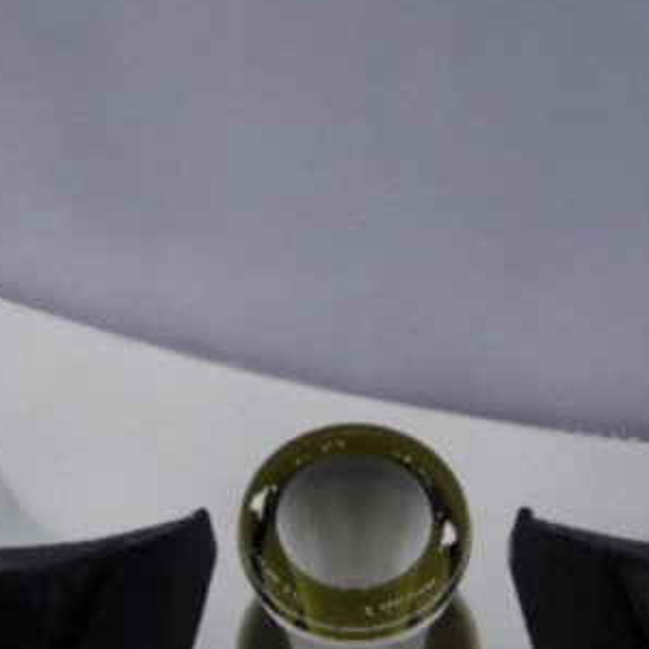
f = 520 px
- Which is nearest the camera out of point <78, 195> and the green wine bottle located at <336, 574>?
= green wine bottle located at <336, 574>
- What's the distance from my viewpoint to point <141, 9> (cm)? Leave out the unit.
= 25.9
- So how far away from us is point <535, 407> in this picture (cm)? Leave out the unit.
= 39.9
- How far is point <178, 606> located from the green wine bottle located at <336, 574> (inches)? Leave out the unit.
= 1.3
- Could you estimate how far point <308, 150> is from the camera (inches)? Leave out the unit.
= 11.7
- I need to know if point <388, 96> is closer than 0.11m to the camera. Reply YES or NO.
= NO.
